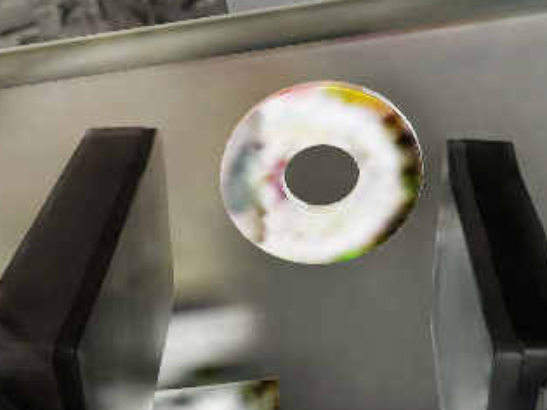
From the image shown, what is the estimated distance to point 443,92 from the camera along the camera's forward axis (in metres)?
0.09

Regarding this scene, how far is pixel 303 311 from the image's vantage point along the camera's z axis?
106mm

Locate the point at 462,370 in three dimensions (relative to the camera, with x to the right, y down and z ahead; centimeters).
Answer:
(1.5, 1.3, 6.9)

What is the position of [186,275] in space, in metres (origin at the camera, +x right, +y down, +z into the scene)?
(-0.010, 0.008, 0.104)

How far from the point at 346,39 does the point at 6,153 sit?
0.04 m

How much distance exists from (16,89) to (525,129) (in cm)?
5.5

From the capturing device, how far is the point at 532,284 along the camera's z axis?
0.06m

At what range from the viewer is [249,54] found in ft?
0.30

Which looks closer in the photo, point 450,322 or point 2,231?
point 450,322

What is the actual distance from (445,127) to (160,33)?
3.6 cm

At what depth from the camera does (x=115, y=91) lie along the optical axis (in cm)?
9.4

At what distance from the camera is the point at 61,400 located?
2.34 inches

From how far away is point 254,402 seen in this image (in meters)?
0.11

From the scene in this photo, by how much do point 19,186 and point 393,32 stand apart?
45 millimetres

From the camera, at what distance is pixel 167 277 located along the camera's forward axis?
0.299ft

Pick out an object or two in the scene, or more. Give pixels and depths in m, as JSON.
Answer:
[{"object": "washer", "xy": [356, 214], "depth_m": 0.097}]
